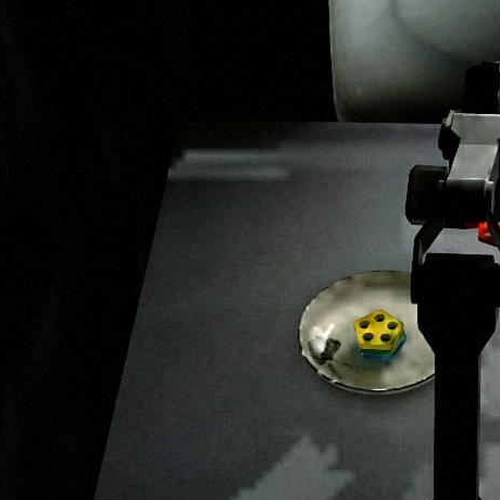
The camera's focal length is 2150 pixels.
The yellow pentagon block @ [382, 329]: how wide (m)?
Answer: about 0.05 m
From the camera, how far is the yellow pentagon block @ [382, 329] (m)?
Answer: about 2.30 m
